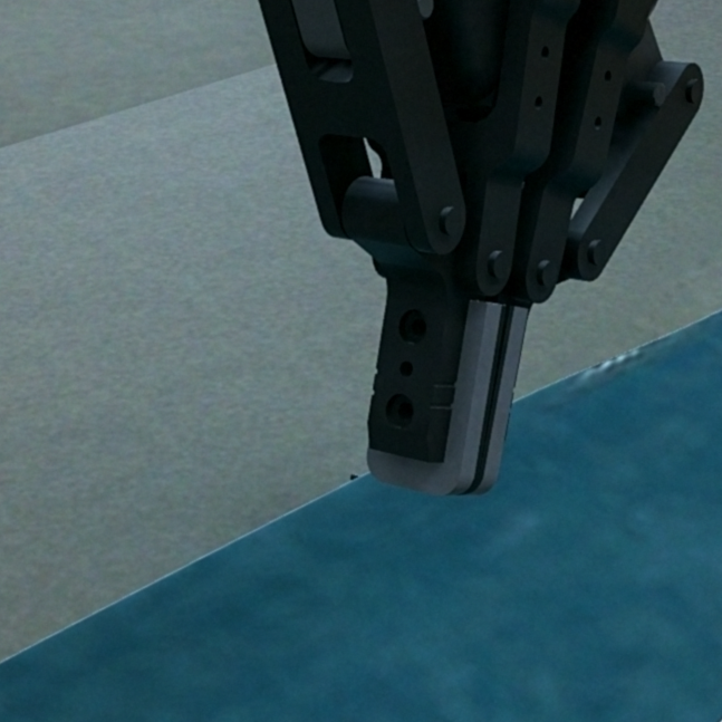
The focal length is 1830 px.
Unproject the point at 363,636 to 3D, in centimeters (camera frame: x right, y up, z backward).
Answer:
(0.1, -7.0, -46.1)

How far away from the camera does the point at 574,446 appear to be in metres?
0.534

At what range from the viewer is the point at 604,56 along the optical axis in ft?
1.139

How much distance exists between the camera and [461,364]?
0.343 meters

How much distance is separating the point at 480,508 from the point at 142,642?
10.5cm

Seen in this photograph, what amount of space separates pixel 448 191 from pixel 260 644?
0.575 feet

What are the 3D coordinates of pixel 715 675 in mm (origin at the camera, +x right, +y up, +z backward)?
(87, -77, -447)

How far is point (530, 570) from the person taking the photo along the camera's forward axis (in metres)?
0.484

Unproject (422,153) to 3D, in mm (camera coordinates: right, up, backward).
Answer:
(11, 36, -314)

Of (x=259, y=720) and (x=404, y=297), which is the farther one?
(x=259, y=720)

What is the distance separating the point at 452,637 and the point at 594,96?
167 millimetres

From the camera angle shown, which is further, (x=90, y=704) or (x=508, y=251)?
(x=90, y=704)

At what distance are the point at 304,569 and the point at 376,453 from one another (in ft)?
0.453

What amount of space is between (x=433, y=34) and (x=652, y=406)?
0.249 meters

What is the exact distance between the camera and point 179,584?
0.481m

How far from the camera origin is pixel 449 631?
18.23 inches

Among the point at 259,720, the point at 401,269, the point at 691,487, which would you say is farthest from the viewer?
the point at 691,487

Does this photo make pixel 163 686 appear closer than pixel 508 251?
No

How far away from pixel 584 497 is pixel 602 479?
0.011 metres

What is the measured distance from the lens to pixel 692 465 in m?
0.525

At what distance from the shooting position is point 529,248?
0.347 metres

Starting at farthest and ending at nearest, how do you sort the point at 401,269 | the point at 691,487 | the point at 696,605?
the point at 691,487 > the point at 696,605 > the point at 401,269

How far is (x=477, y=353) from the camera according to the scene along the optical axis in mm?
341
